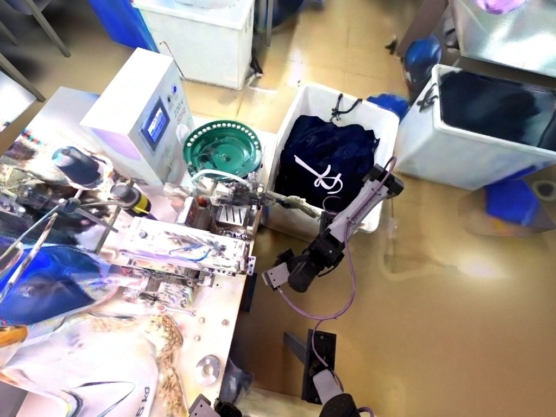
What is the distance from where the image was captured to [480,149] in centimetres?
163.0

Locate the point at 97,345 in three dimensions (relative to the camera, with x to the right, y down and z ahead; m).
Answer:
(-0.535, 0.404, 0.674)

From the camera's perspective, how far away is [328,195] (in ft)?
4.605

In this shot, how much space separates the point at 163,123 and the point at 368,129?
1430 millimetres

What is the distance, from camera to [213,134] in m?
0.905

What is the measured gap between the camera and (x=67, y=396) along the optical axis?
19.06 inches

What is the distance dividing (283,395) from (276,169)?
138.6 centimetres

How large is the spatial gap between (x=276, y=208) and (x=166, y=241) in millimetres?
820

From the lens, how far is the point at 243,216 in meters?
0.846

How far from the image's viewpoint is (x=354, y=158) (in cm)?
153.9

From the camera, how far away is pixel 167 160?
86.6 centimetres

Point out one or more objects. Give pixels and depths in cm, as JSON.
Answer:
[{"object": "white bin", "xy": [430, 157], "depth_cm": 180.7}, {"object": "white touch screen control cabinet", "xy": [138, 114], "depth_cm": 65.1}, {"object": "green bowl", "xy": [240, 162], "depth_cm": 89.0}]

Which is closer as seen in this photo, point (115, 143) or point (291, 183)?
point (115, 143)

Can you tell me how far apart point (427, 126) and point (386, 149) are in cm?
54.3

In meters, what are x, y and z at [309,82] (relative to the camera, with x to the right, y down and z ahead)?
(0.213, -0.858, 1.553)

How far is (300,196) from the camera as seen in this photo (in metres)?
1.381

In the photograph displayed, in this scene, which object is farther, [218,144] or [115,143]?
[218,144]
